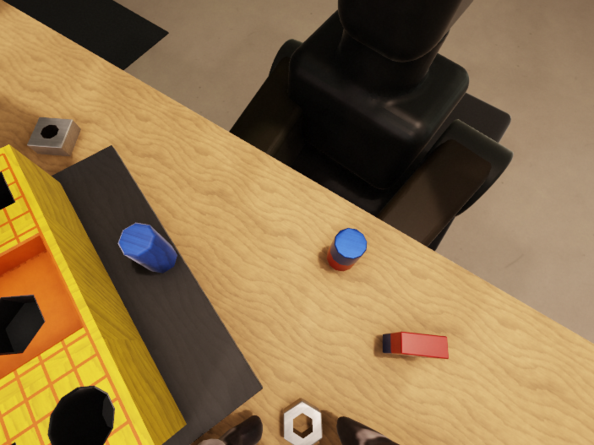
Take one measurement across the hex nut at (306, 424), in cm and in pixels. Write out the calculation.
Physical size: about 2.2 cm
Opposite edges: (283, 424), (321, 424)
Size in pixels = 321 - 283 = 38 px
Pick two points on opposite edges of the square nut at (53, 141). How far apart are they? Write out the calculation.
Physical size: about 3.0 cm
Opposite edges: (52, 155), (55, 118)
Size in pixels = sqrt((55 - 52)^2 + (155 - 118)^2) = 37 px
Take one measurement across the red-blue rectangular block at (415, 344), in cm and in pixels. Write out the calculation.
Physical size: about 3.8 cm
Opposite edges: (382, 341), (447, 348)
Size in pixels = sqrt((447 - 382)^2 + (348 - 341)^2) = 65 px
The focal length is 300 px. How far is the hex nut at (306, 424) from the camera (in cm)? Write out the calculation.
Distance from the camera = focal length * physical size / size in pixels = 300 * 2.2 / 38 = 17.4 cm
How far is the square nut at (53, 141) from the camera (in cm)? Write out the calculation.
Distance from the camera = focal length * physical size / size in pixels = 300 * 3.0 / 37 = 24.3 cm
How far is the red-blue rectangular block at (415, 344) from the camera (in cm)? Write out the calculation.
Distance from the camera = focal length * physical size / size in pixels = 300 * 3.8 / 65 = 17.5 cm
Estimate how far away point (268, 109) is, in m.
0.489
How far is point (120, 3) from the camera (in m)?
1.420
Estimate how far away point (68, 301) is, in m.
0.134
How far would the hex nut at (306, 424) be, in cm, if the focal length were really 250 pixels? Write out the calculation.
Distance from the camera = focal length * physical size / size in pixels = 250 * 2.2 / 38 = 14.5 cm
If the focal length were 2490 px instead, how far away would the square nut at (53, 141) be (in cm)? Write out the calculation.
Distance from the camera = focal length * physical size / size in pixels = 2490 * 3.0 / 37 = 201.9 cm
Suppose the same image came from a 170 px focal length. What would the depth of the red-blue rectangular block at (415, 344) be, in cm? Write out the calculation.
Distance from the camera = focal length * physical size / size in pixels = 170 * 3.8 / 65 = 9.9 cm
